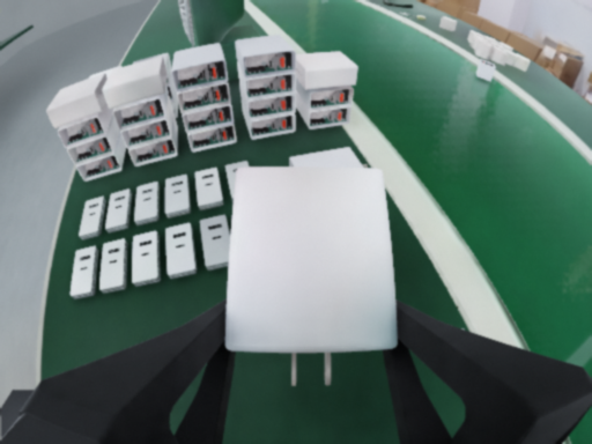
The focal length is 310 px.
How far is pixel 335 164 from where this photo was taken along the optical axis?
0.276 m

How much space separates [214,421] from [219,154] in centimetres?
29.3

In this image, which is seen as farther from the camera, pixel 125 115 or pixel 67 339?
pixel 125 115

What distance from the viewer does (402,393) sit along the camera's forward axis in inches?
3.19

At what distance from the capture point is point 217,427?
0.075m

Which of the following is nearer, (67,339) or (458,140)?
(67,339)

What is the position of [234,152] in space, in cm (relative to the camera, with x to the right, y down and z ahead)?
(-6.9, -7.8, 33.0)

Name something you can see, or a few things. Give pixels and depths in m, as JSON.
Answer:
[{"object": "white charger", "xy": [285, 278], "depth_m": 0.092}]

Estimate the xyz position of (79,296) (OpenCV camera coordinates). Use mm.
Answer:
(-185, 64, 211)

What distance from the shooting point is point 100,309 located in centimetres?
21.0

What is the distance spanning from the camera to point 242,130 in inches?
14.05

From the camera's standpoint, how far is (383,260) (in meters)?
0.094

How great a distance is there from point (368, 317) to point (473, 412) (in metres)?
0.046

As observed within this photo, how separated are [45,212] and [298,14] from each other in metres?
1.537

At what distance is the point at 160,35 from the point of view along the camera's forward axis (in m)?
0.679

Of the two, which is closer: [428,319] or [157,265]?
[428,319]

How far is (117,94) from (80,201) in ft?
0.419

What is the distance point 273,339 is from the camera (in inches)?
3.36
